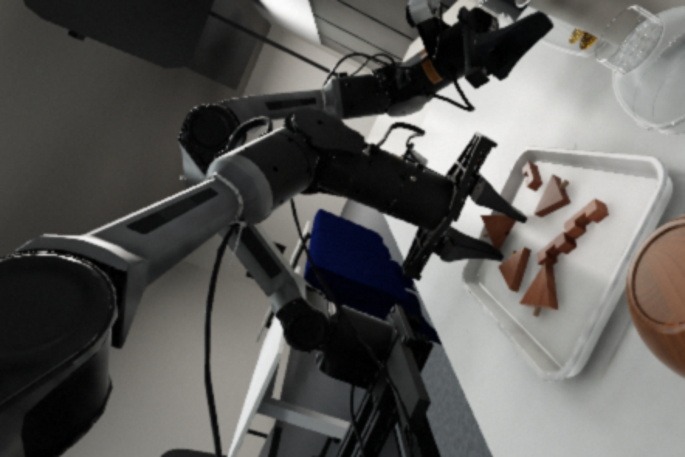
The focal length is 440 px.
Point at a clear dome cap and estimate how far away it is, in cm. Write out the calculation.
Position in the image: (676, 81)
Edge pixels: (675, 134), (678, 7)
Apparent span = sqrt((678 - 675)^2 + (134 - 7)^2) = 127 px
Actual span: about 8.3 cm
Distance from the camera = focal length * actual span / apparent span = 440 * 8.3 / 127 = 28.8 cm
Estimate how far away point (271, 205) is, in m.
0.338
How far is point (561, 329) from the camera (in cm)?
34.1
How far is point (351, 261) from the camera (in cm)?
110.3
